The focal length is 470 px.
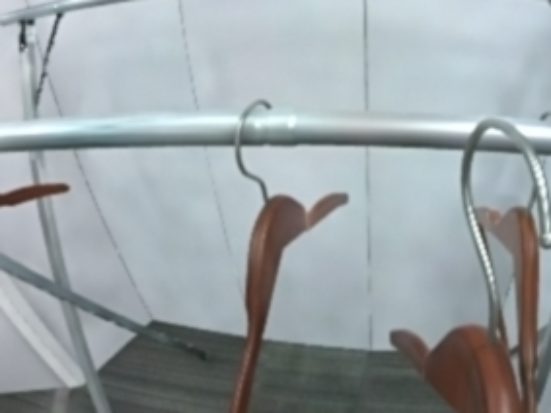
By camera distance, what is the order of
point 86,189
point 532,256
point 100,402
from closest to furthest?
1. point 532,256
2. point 100,402
3. point 86,189

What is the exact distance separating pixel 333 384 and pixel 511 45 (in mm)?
1146

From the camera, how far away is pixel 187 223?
4.449 ft

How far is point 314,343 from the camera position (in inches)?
61.90

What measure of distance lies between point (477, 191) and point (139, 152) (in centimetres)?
87.8

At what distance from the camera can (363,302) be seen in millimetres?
1358

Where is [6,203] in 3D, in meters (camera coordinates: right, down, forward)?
(-0.381, -0.006, 0.588)

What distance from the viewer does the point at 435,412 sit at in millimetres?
1295

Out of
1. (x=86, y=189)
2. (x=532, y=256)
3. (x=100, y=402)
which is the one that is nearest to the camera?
(x=532, y=256)

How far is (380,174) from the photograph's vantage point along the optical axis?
41.04 inches

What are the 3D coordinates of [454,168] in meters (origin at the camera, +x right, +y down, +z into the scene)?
(0.400, -0.088, 0.993)

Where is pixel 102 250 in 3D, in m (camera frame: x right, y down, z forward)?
(-0.582, 0.139, 1.490)

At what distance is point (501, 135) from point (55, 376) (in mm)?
1725

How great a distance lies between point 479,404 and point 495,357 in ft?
0.061

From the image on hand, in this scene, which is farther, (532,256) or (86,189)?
(86,189)

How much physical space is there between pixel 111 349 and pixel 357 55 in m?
1.378

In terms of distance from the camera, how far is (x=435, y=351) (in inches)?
8.63

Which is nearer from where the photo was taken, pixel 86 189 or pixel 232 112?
pixel 232 112

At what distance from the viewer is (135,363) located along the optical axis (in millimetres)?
1624

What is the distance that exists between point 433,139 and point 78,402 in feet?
5.486

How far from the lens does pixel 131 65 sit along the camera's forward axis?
107.1 cm

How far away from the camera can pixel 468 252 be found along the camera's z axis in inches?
45.29
